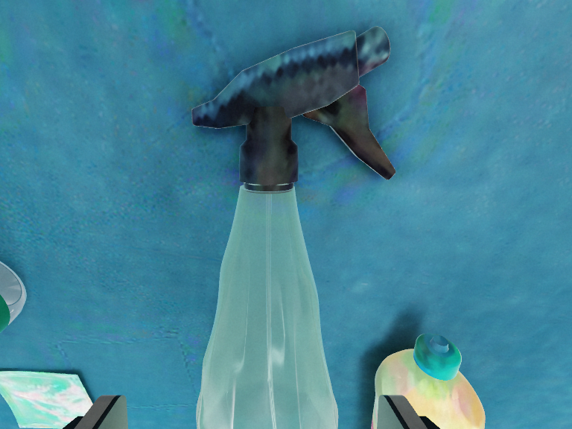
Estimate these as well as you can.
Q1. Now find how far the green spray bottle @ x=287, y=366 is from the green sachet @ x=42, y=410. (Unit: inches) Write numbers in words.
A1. Eleven inches.

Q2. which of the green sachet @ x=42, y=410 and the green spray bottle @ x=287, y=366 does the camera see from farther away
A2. The green sachet.

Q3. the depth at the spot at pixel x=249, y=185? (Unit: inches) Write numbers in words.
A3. Five inches.

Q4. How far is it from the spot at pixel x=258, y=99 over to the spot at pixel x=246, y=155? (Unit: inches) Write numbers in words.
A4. One inch.

